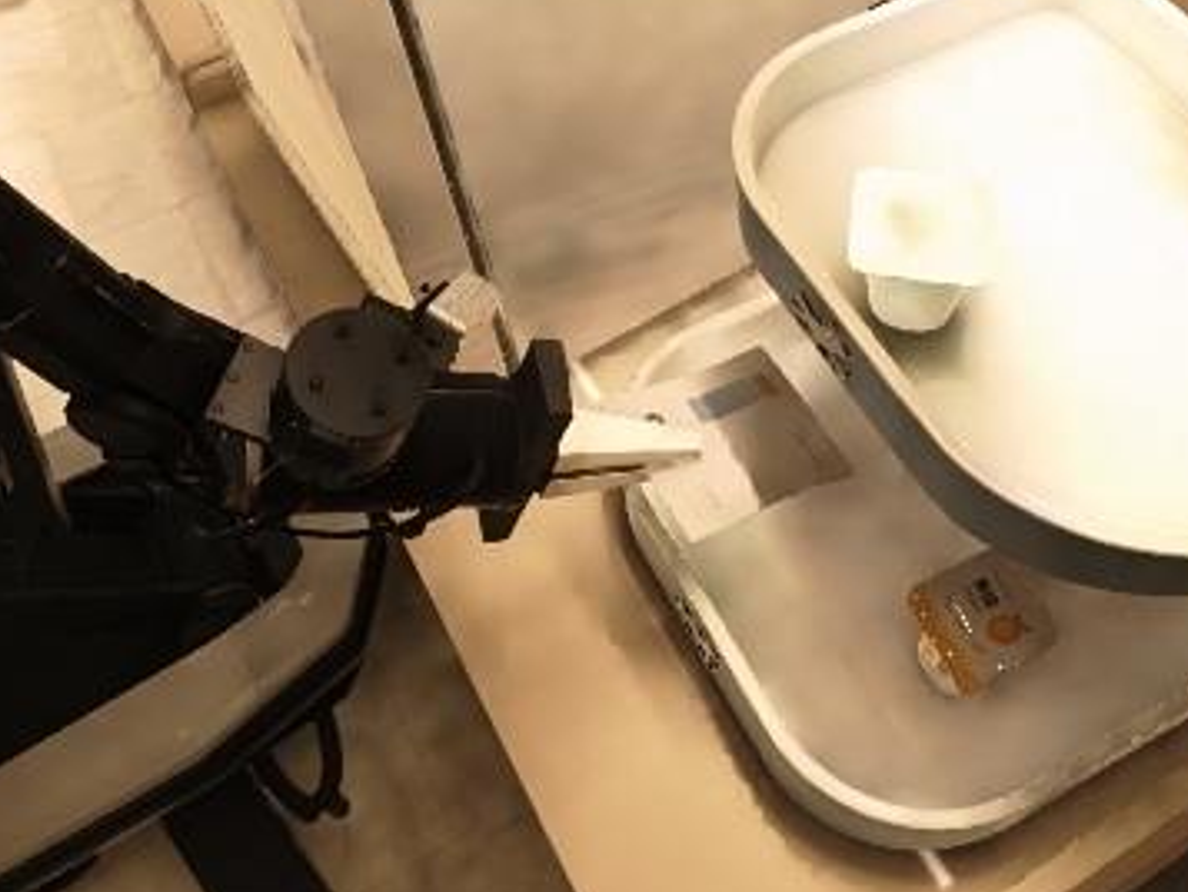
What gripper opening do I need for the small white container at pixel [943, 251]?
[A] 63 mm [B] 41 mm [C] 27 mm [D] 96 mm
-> A
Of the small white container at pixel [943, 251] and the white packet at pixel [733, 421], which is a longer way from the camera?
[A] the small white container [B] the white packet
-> B
